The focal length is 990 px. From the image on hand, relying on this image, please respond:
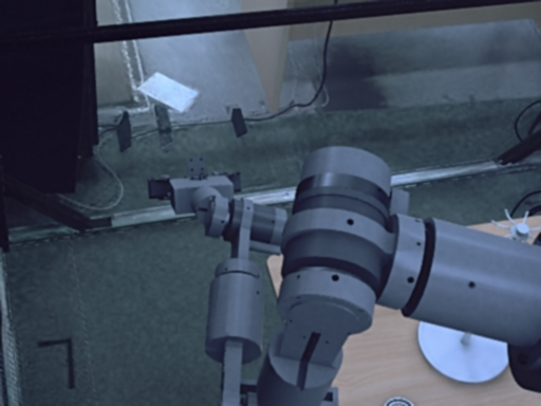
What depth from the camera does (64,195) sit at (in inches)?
126.51

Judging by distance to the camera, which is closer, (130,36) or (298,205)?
(298,205)

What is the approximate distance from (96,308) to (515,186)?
148.9 cm

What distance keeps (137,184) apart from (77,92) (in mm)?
551

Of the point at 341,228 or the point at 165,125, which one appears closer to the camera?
the point at 341,228

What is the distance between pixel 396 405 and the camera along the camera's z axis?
82.30 inches

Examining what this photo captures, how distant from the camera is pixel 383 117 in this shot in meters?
3.581

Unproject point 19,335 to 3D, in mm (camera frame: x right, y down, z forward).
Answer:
(-724, 383, 2872)

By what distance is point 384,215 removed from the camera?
0.887 metres

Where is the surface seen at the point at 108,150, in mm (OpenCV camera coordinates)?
(-547, -176, 3352)

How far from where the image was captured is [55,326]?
2.903 m

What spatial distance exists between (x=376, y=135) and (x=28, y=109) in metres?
1.290

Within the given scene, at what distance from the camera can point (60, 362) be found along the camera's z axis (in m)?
2.831

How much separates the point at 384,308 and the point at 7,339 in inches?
45.73

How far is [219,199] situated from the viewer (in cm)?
134.3

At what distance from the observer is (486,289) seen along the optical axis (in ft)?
2.823

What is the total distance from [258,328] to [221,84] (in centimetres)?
245.0

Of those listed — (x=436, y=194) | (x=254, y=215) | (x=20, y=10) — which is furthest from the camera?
(x=436, y=194)

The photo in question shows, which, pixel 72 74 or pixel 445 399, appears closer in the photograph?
pixel 445 399

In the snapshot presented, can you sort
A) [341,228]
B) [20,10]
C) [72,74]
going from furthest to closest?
[72,74]
[20,10]
[341,228]

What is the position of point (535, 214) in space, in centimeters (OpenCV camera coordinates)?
(89.5, 3.8, 336.3)

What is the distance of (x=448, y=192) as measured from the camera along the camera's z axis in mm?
3384

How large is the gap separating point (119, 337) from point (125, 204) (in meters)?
0.499
